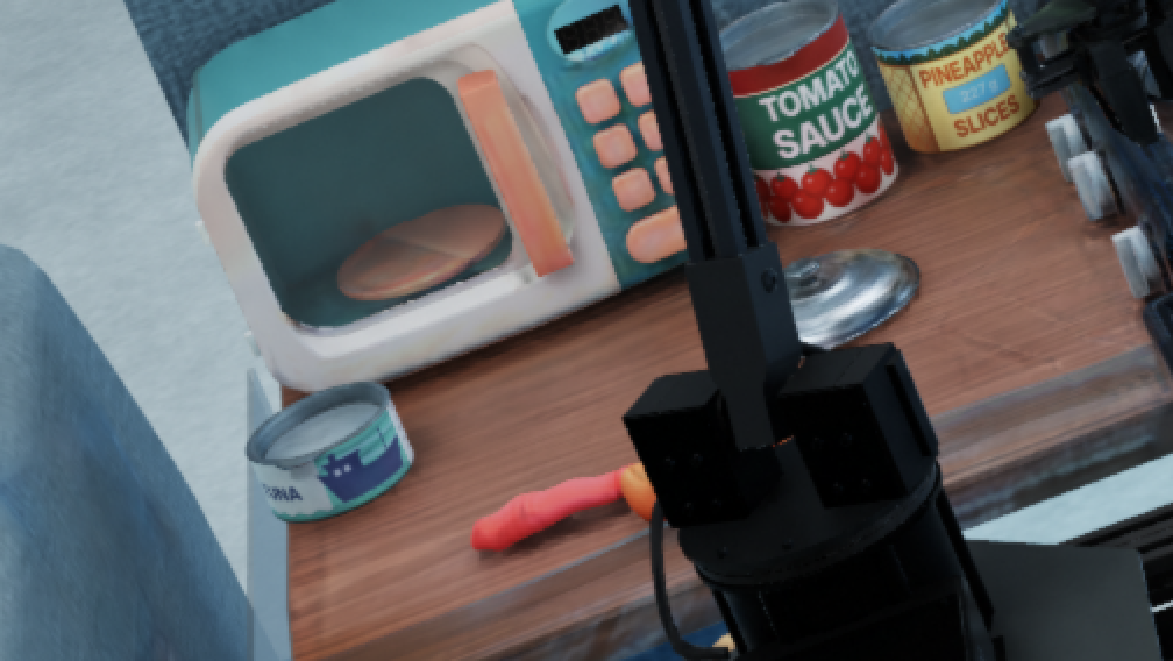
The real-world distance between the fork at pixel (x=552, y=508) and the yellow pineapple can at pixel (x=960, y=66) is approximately 0.3 m.
